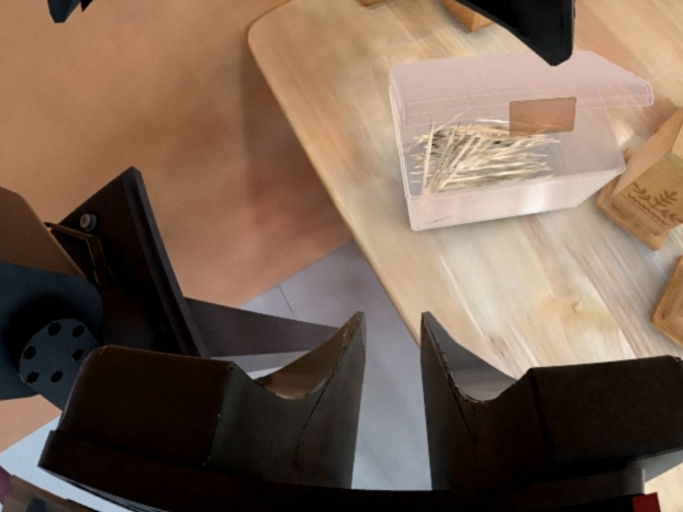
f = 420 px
> Which one's further back, the wooden holder at [635, 227] or pixel [445, 389]?
The wooden holder at [635, 227].
> Which one's further back, pixel [90, 216] or pixel [6, 311]?
Pixel [90, 216].
> Which one's further back, pixel [340, 86] or pixel [52, 387]?
Pixel [340, 86].
> Which one's further back, pixel [521, 47] or pixel [306, 440]?
Pixel [521, 47].
> need distance the wooden holder at [635, 227] to pixel [52, 387]
32.5 cm.
